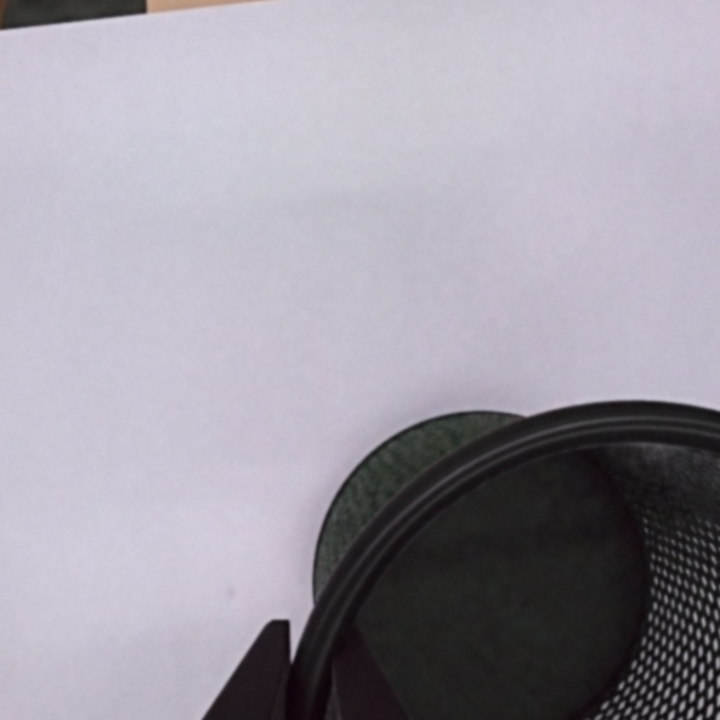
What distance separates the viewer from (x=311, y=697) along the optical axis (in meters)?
0.092

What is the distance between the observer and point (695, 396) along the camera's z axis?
21.4cm

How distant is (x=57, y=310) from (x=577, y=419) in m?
0.159

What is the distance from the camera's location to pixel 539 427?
0.309 ft

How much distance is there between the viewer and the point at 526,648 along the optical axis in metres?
0.189

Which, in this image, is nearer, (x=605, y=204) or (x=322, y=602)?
(x=322, y=602)

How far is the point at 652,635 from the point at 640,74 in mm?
149

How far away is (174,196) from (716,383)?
0.525 ft

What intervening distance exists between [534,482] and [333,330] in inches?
2.64

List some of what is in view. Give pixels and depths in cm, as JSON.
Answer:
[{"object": "black mesh cup", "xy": [446, 588], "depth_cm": 18.9}]

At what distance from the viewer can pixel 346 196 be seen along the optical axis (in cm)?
21.1

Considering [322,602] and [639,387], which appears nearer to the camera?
[322,602]

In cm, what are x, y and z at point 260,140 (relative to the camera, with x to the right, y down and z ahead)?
(-2.7, -6.1, 21.0)

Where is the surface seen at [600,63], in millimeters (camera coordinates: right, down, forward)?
(67, -83, 213)

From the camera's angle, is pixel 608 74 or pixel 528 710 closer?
pixel 528 710

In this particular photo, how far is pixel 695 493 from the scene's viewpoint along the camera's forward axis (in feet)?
0.459

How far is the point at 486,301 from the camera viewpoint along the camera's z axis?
0.212 m

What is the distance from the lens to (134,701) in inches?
8.14
